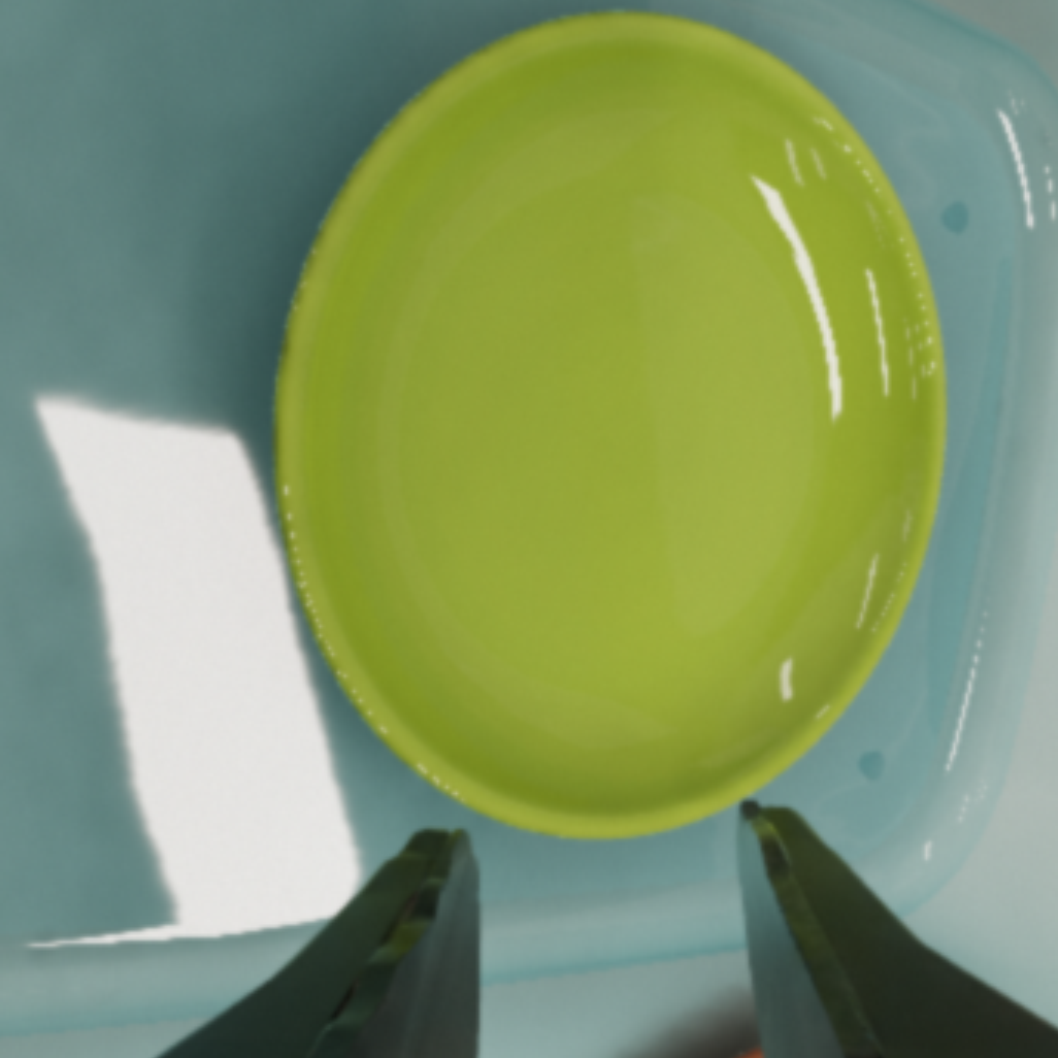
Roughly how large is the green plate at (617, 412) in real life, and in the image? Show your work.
True size ≈ 14.8 cm
Edge pixels: (609, 13), (609, 837)
Size in the image = 837 − 13 = 824 px
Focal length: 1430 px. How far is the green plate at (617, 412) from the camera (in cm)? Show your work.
Distance = focal length × true size ÷ size in the image = 1430 × 14.8 ÷ 824 = 25.7 cm
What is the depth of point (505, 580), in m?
0.266
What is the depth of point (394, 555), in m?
0.251
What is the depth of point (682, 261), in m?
0.277
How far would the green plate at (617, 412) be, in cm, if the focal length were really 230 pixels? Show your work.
Distance = focal length × true size ÷ size in the image = 230 × 14.8 ÷ 824 = 4.1 cm
